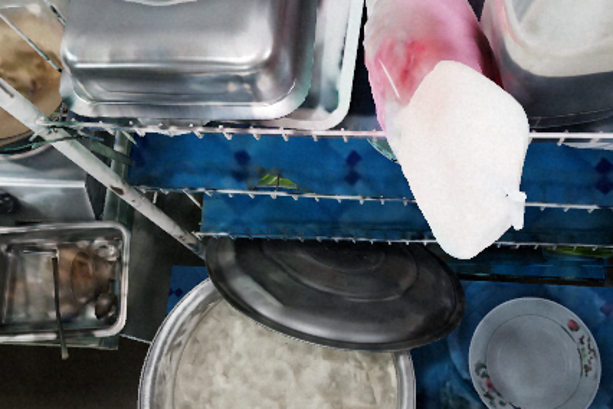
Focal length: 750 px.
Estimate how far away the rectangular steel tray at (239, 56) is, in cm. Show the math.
Actual size ≈ 24.1 cm
Edge pixels: (69, 5), (317, 10)
Apparent size = √((317 − 69)² + (10 − 5)²) = 248 px
Distance from the camera = focal length × actual size / apparent size = 750 × 24.1 / 248 = 72.9 cm
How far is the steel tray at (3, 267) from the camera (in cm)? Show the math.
Actual size ≈ 19.2 cm
Edge pixels: (52, 222), (52, 339)
Apparent size = 339 − 222 = 117 px
Distance from the camera = focal length × actual size / apparent size = 750 × 19.2 / 117 = 123.1 cm
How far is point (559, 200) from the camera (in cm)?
98.9
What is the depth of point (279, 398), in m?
1.268
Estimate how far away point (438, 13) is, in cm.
64.6
